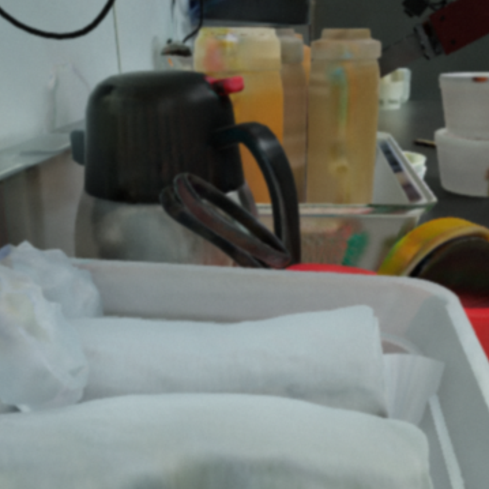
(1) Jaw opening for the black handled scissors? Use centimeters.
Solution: 2.5 centimetres
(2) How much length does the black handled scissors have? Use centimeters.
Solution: 7.5 centimetres
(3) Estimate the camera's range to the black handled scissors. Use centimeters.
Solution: 27.6 centimetres
